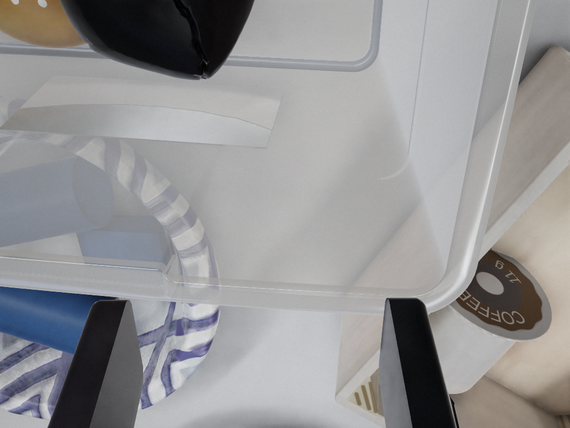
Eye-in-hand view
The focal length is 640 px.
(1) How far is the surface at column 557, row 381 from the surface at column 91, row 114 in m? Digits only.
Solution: 0.223
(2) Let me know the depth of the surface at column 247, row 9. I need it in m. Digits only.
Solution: 0.181
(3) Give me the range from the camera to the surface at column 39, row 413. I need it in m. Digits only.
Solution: 0.287
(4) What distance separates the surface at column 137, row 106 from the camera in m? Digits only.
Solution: 0.209
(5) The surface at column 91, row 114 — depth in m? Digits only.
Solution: 0.204
